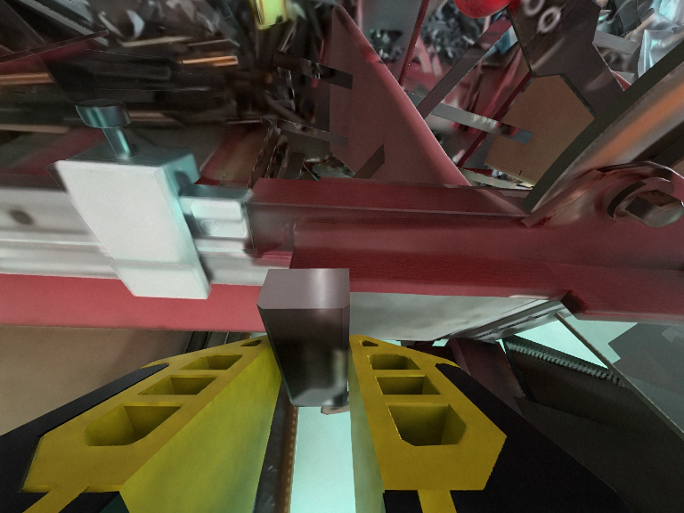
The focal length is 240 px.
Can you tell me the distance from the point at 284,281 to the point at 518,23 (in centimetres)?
19.5

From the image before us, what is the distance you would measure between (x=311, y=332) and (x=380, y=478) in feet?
0.136

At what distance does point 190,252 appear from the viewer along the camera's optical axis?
0.480 feet

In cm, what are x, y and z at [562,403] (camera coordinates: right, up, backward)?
(17.8, -11.9, -19.4)

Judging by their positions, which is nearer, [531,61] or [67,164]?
[67,164]

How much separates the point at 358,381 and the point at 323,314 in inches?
0.72

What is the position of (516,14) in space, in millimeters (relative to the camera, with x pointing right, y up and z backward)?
(97, 135, -134)

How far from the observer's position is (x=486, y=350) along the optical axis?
0.247 metres

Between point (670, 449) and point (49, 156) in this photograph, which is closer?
point (670, 449)

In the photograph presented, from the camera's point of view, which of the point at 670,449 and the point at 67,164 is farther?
the point at 670,449

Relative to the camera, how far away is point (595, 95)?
160 millimetres

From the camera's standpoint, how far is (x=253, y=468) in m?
0.063

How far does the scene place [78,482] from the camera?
27mm

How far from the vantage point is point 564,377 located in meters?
0.201

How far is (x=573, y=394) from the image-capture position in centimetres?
19.2

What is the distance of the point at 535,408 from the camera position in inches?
7.87

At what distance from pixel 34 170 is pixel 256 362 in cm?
84.8
